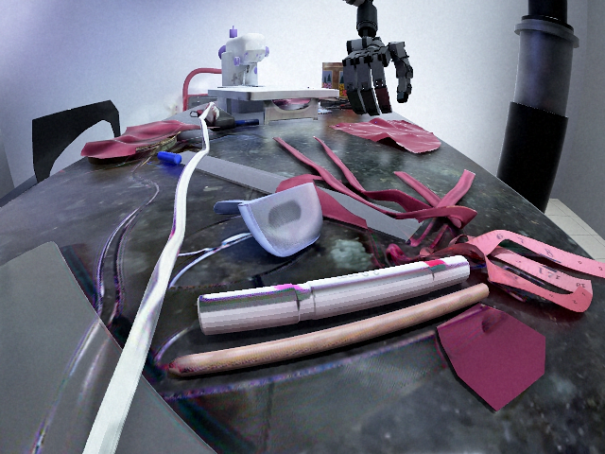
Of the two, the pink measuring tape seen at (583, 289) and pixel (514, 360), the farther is the pink measuring tape seen at (583, 289).
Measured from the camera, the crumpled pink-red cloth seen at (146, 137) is 0.43 m away.
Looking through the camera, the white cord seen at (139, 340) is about 0.08 m away.
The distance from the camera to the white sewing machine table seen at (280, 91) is 0.53 m.
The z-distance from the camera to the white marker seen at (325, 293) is 0.13 m.
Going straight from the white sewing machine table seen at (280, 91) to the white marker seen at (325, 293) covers 0.49 m.
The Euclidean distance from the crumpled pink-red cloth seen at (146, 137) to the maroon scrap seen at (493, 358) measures 0.50 m.
